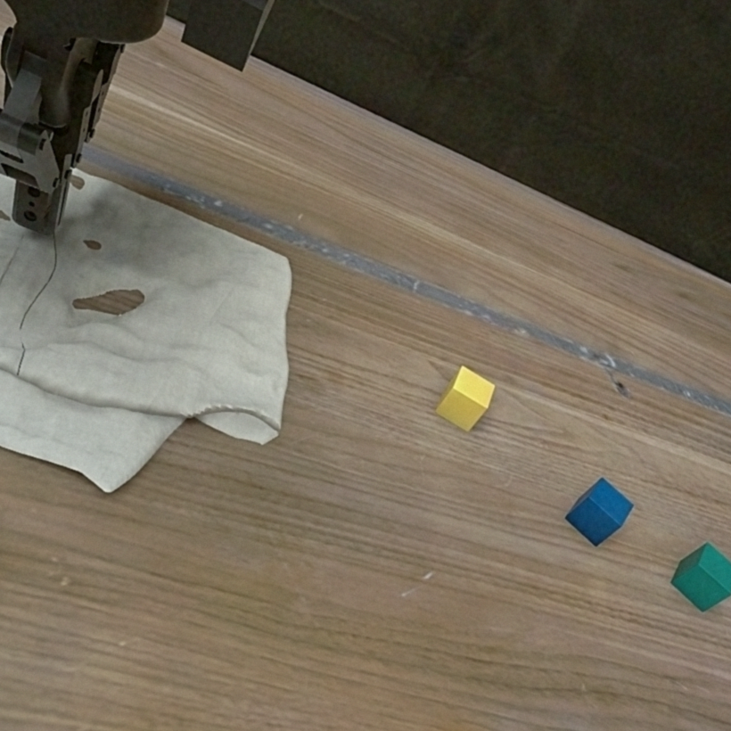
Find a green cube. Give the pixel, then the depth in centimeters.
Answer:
(700, 587), 39.9 centimeters

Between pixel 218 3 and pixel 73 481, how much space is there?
0.203 m

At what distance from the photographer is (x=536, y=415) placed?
0.471 metres

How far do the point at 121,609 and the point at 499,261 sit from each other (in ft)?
1.436

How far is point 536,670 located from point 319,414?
0.569ft

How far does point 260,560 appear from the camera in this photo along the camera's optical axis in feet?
1.017

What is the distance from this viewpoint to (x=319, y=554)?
32.4 cm

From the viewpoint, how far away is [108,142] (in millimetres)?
482

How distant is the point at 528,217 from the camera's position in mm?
692

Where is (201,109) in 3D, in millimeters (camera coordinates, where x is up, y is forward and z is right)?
(207, 567, -132)

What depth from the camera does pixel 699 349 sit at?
0.651m

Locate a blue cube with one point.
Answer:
(595,506)

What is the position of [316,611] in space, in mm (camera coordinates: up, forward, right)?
(-110, 304, -22)

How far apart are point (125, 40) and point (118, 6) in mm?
15

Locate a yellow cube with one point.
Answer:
[472,400]

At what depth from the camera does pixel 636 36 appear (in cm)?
64.2

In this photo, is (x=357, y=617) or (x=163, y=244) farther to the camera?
(x=163, y=244)

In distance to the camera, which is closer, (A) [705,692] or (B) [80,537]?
(B) [80,537]

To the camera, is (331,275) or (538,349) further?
(538,349)

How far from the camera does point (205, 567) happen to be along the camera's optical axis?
11.69 inches
